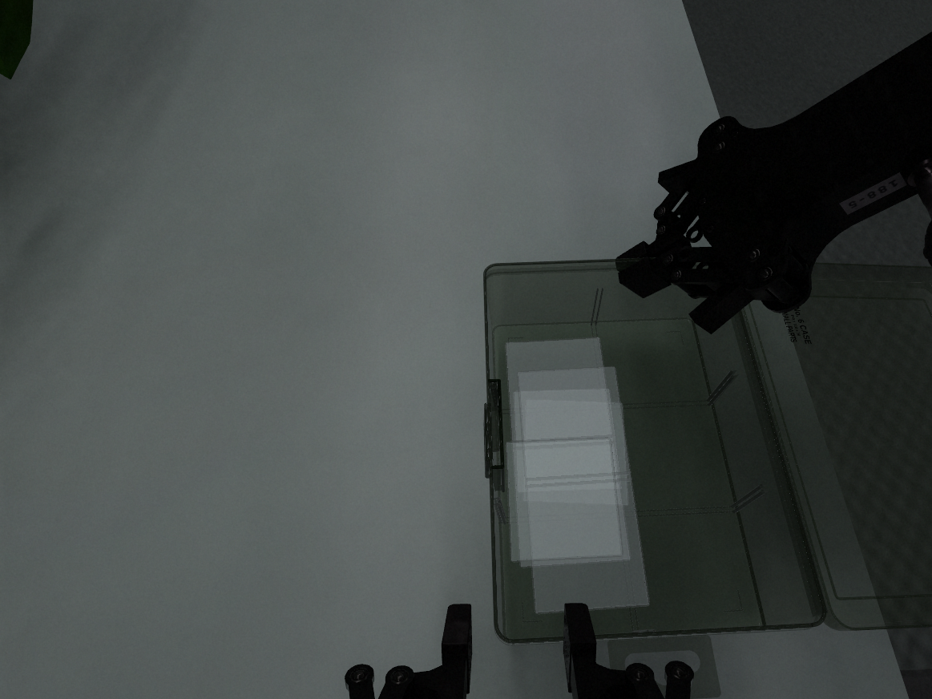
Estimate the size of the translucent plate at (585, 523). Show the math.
Physical size ≈ 5.1 cm
Edge pixels: (561, 439), (566, 559)
Apparent size = √((566 − 561)² + (559 − 439)²) = 120 px
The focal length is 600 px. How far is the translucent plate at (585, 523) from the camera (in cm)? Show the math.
Distance = focal length × physical size ÷ apparent size = 600 × 5.1 ÷ 120 = 25.5 cm
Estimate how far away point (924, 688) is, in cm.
67.3
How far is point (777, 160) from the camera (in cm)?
23.8
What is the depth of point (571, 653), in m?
0.17
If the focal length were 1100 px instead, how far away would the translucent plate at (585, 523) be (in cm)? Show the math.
Distance = focal length × physical size ÷ apparent size = 1100 × 5.1 ÷ 120 = 46.8 cm
